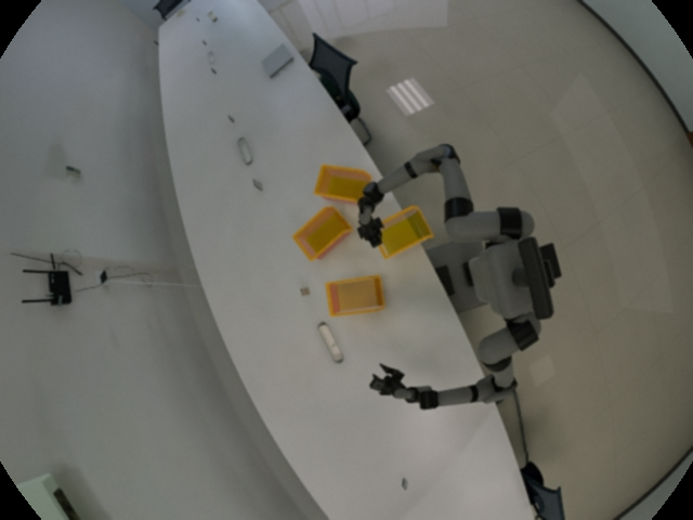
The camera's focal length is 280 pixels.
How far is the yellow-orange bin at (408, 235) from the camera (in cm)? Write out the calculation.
Actual size ~ 15.0 cm
Edge pixels: (393, 215), (409, 247)
Apparent size = sqrt((409 - 393)**2 + (247 - 215)**2) = 36 px
Distance from the camera = focal length * actual size / apparent size = 280 * 15.0 / 36 = 116.7 cm
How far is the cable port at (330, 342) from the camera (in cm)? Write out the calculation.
Actual size ~ 23.1 cm
Edge pixels: (320, 321), (341, 363)
Apparent size = sqrt((341 - 320)**2 + (363 - 321)**2) = 47 px
Distance from the camera = focal length * actual size / apparent size = 280 * 23.1 / 47 = 137.6 cm
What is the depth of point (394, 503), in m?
1.137
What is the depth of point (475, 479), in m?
1.052
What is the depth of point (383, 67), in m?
2.126
